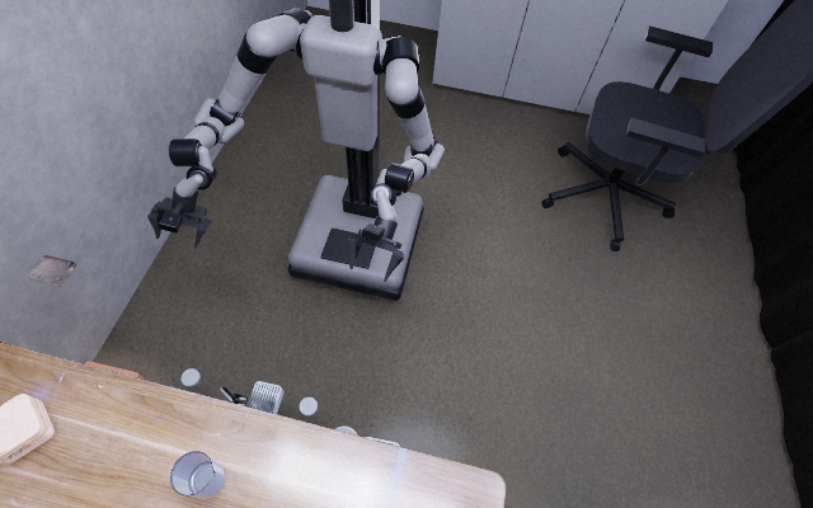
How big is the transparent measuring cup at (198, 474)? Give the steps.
Physical span: about 8.0 cm
Opposite edges: (184, 495), (210, 458)
Span in pixels = sqrt((210 - 184)^2 + (495 - 458)^2) = 45 px
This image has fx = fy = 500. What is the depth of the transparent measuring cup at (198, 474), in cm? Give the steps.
Depth = focal length * physical span / span in pixels = 500 * 8.0 / 45 = 88.9 cm
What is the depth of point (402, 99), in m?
1.242
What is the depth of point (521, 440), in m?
1.862
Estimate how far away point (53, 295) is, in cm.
166.9
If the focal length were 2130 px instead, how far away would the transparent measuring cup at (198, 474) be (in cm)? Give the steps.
Depth = focal length * physical span / span in pixels = 2130 * 8.0 / 45 = 378.7 cm
